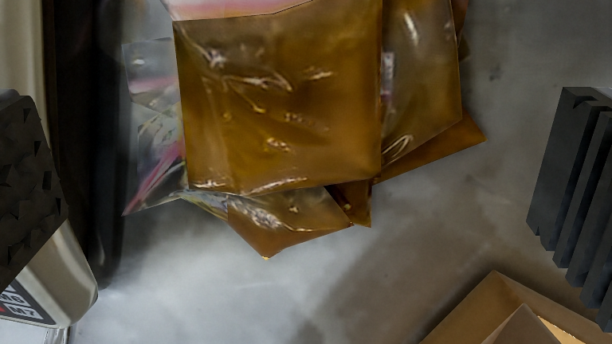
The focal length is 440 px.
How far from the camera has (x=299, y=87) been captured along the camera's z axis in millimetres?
157

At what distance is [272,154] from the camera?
0.174 metres

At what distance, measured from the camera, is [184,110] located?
169mm

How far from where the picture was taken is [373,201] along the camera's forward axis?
0.223m

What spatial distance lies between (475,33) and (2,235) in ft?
0.609

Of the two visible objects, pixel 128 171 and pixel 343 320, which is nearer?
pixel 128 171

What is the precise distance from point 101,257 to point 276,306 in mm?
100

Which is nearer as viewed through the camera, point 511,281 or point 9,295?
point 9,295

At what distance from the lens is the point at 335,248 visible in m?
0.234

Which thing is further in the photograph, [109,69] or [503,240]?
[503,240]

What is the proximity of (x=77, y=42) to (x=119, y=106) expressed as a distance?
0.034 metres

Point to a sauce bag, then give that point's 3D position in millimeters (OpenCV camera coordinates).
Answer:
[316, 214], at (5, 20, 204)

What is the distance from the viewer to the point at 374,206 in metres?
0.224

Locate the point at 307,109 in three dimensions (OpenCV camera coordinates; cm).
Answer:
(0.1, -2.3, 16.3)

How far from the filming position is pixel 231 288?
0.814ft

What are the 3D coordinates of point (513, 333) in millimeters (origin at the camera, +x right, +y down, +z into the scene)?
(64, 50, 138)

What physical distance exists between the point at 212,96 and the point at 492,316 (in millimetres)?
155

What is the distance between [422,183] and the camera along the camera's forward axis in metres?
0.218
